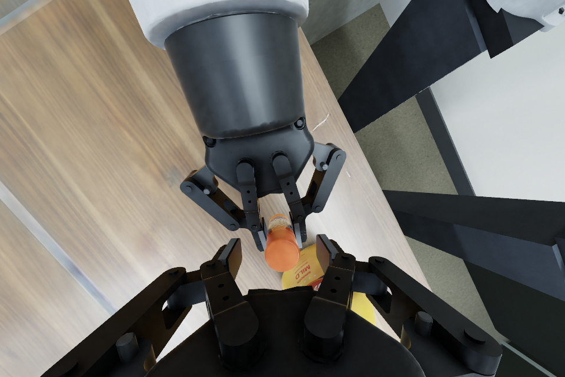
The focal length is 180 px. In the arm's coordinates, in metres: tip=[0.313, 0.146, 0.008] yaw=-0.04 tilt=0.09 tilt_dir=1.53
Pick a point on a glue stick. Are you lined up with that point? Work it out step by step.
Glue stick: at (283, 220)
Spot straight below the gripper: (278, 231)
Error right in the image ≈ 0.005 m
Error up in the image ≈ 0.013 m
Image right, in the arm's axes = (cos(yaw), sin(yaw)) = (cos(-0.04), sin(-0.04)) = (0.999, -0.040)
Image up, in the arm's axes = (-sin(yaw), cos(yaw)) = (0.040, 0.999)
Move = error right * image right + error up * image up = 0.005 * (0.999, -0.040) + 0.013 * (0.040, 0.999) = (0.006, 0.013) m
Target = tip + move = (0.313, 0.146) + (0.006, 0.013) = (0.319, 0.159) m
Distance to move = sqrt(0.006^2 + 0.013^2) = 0.014 m
Lined up (within 0.02 m)? 0.014 < 0.02, so yes
